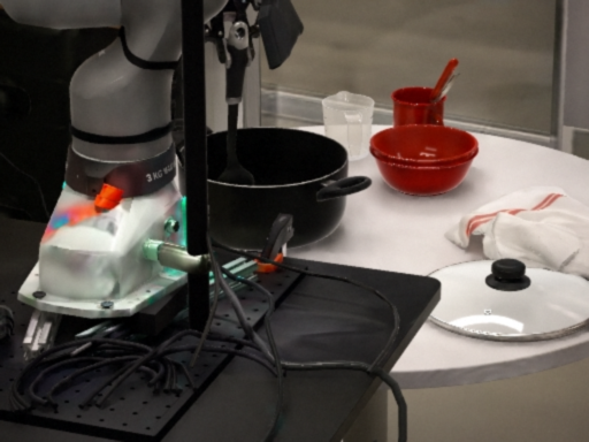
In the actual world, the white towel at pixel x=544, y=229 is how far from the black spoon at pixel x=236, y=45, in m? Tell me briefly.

Roughly 0.49 m.

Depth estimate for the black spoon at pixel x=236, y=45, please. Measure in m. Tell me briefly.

Roughly 2.81 m from the viewpoint.

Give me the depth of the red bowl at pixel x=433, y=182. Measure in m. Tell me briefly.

Somewhere near 3.11 m.

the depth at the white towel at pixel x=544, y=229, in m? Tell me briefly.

Around 2.86 m.

